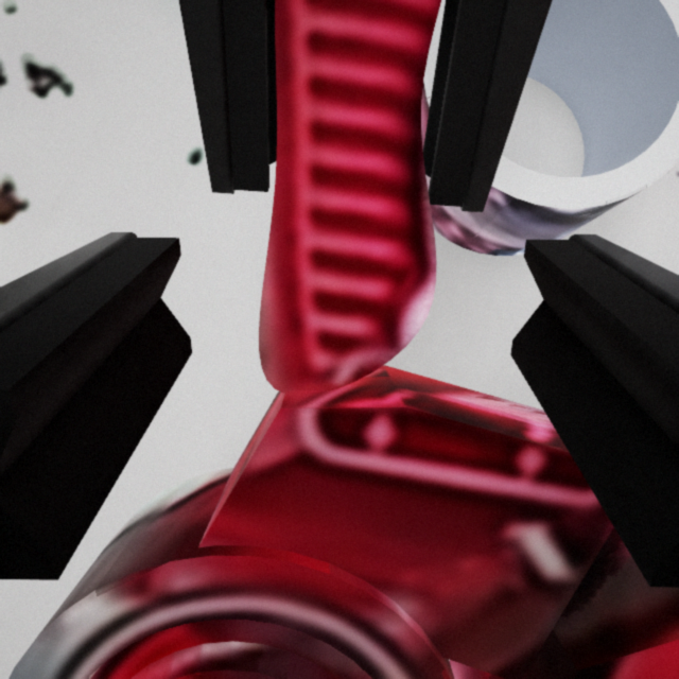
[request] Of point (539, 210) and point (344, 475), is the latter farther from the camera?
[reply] nope
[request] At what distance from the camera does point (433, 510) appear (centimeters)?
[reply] approximately 11.7 cm
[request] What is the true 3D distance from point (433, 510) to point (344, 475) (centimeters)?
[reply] approximately 2.0 cm
